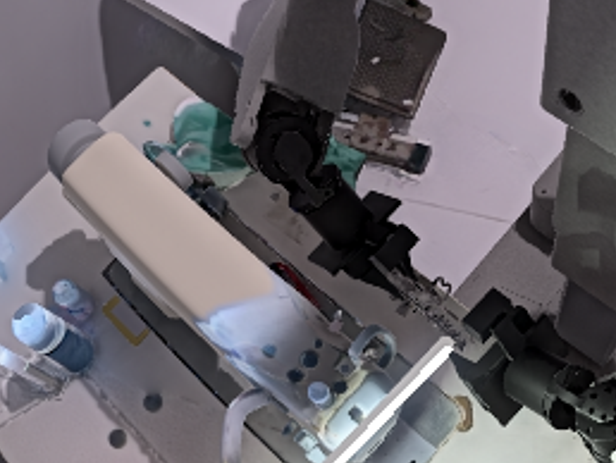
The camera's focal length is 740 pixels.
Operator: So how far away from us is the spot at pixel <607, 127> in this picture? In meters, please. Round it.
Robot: about 0.57 m
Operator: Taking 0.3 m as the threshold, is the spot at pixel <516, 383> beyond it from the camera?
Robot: yes
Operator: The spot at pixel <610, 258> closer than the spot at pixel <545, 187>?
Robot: yes
